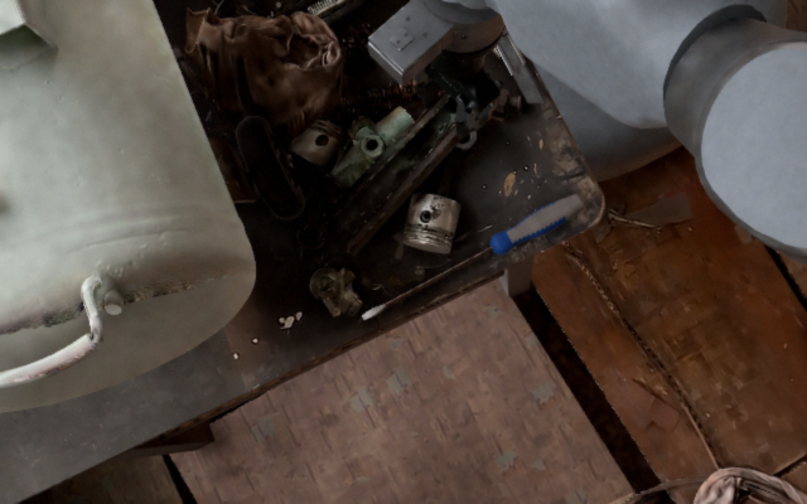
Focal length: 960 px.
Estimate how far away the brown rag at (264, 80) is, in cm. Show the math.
Physical size: about 13.8 cm
Endpoints: (205, 78), (341, 84)
Size in pixels = sqrt((341 - 205)^2 + (84 - 78)^2) = 136 px
Distance from the camera = focal length * physical size / size in pixels = 960 * 13.8 / 136 = 97.4 cm
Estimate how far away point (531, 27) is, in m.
0.577
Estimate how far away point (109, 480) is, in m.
1.742
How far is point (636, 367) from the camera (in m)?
1.675
